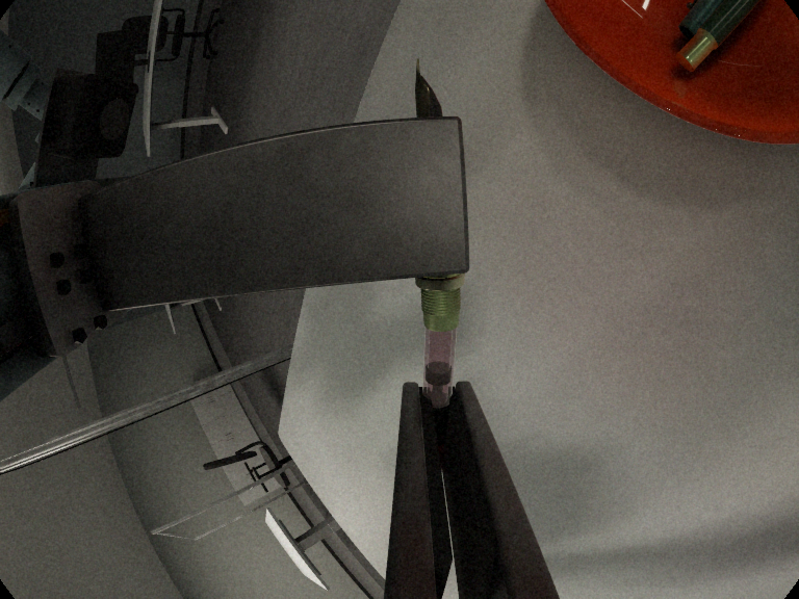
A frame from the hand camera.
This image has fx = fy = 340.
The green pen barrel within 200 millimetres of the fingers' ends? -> Yes
